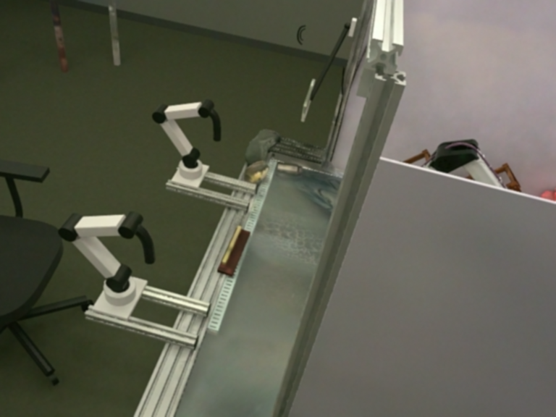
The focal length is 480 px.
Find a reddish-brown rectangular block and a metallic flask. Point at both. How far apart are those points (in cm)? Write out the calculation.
Reddish-brown rectangular block: at (226, 268), depth ≈ 148.8 cm
Metallic flask: at (296, 169), depth ≈ 191.7 cm
Offset in the image plane ≈ 41.8 cm
Depth offset = 191.7 - 148.8 = 42.9 cm
Distance = √(offset in the image plane² + depth offset²) = √(41.8² + 42.9²) = 59.9 cm
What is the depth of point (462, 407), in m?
0.752
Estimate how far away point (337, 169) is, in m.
1.997
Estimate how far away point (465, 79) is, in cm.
166.5
